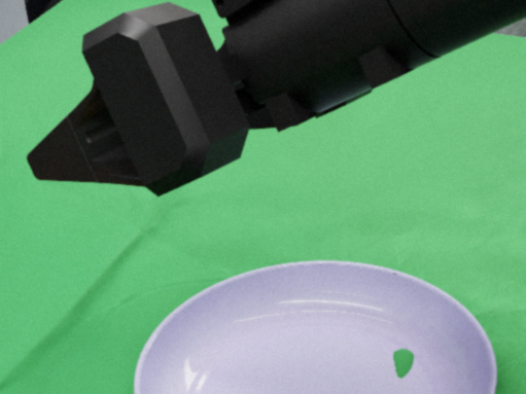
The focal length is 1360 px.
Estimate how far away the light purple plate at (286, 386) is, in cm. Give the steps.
Real size ≈ 19.8 cm
Edge pixels: (134, 384), (496, 384)
Apparent size = 496 − 134 = 362 px
Depth = focal length × real size / apparent size = 1360 × 19.8 / 362 = 74.4 cm
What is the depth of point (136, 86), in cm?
45.9
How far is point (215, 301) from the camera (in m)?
0.826
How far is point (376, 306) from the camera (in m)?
0.819
